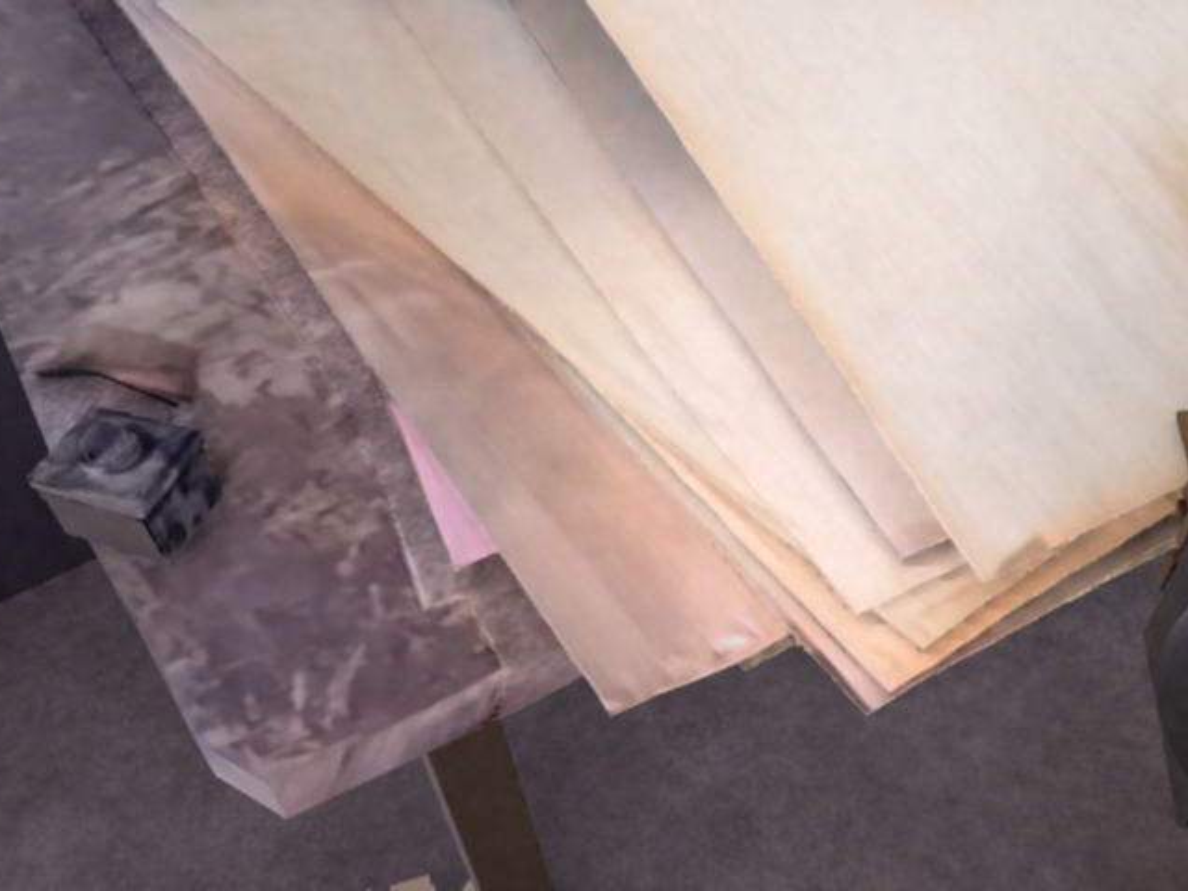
The distance between the lens and the wide veneer sheet at 765,429 is 31.1 inches.
The distance from the wide veneer sheet at 765,429 to the gray switch box at 169,479 is 14.3 inches.
The scene depth at the gray switch box is 34.5 inches.
The gray switch box has a width of 4.3 inches.
